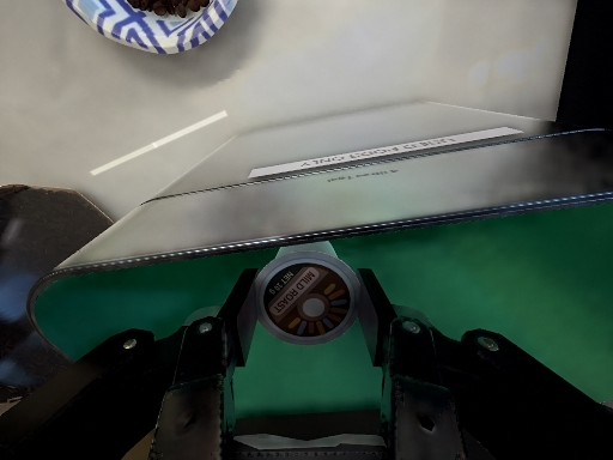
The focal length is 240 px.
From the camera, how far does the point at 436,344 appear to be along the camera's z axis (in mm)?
72

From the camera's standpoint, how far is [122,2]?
185 mm

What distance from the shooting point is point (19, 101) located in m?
0.233

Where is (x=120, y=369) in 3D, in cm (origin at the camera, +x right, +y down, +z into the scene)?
(-4.6, 3.5, 5.9)

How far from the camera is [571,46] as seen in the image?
20.5 centimetres

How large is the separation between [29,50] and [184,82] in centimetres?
13.5

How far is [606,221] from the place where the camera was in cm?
11.3

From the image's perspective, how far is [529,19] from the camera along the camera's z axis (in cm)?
19.9

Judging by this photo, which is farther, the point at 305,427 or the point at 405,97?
the point at 405,97

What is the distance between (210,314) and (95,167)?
0.294 m

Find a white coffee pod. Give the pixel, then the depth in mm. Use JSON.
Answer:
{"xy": [295, 304], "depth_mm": 108}

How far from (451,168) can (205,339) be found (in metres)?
0.094

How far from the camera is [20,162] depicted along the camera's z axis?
0.266 meters

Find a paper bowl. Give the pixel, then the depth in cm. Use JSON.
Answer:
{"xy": [153, 32], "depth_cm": 18.1}

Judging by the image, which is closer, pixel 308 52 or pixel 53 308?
pixel 53 308

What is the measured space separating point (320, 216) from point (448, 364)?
54 mm

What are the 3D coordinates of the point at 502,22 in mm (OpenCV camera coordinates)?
(166, -176, 200)

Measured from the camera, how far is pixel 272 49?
211mm

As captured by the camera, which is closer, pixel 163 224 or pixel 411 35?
pixel 163 224
